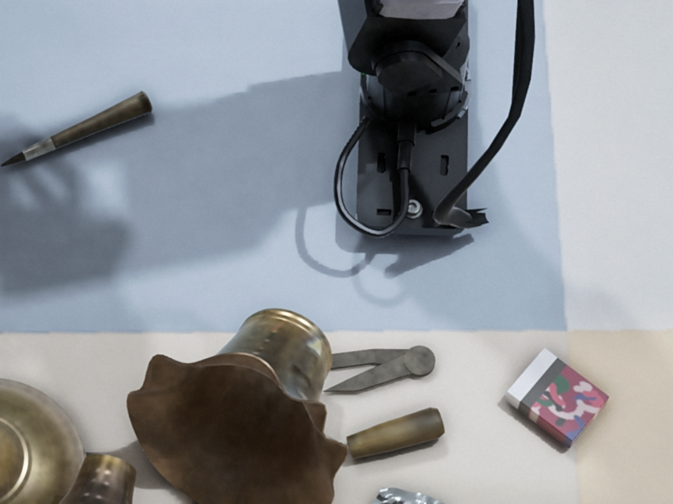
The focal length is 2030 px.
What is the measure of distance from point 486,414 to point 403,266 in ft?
0.36

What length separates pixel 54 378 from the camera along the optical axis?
1.25 m

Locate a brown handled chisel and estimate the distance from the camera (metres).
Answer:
(94, 124), 1.312 metres

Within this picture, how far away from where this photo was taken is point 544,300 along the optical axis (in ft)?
4.20

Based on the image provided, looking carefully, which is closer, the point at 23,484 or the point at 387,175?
the point at 23,484

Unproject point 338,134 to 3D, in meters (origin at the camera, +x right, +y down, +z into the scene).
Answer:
(0.001, -0.077, 1.325)

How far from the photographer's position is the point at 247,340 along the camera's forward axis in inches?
46.76

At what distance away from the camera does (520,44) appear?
1.17 m

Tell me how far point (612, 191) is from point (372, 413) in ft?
0.72

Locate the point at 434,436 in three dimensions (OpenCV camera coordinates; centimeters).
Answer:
(5.9, 11.2, 122.5)

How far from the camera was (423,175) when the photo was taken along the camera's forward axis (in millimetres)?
1282

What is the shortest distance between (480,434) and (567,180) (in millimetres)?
186

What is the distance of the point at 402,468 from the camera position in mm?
1229

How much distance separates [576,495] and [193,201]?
0.31 meters

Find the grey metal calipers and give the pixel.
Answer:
[407, 361]

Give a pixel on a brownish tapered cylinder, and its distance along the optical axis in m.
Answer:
(366, 440), 1.218 m

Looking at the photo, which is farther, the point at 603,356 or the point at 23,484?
the point at 603,356

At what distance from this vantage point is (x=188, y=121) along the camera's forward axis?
132.7 centimetres

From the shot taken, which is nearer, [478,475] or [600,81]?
[478,475]

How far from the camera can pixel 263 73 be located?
4.408 ft

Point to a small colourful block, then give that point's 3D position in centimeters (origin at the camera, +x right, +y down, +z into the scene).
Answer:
(564, 411), at (13.9, 9.7, 123.2)
